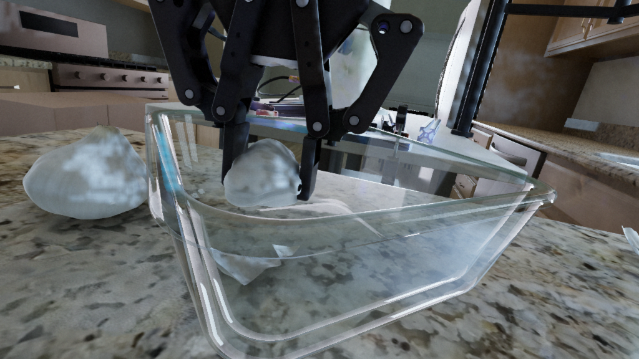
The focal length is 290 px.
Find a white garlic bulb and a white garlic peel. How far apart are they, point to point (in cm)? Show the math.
White garlic bulb: at (257, 172), depth ≈ 15.3 cm
White garlic peel: at (634, 237), depth ≈ 21.8 cm
Offset across the image ≈ 27.6 cm
Depth offset = 21.8 − 15.3 = 6.5 cm
Total distance = √(offset across the image² + depth offset²) = √(27.6² + 6.5²) = 28.4 cm
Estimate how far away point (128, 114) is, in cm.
128.7
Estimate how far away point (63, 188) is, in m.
0.139
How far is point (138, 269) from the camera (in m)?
0.131
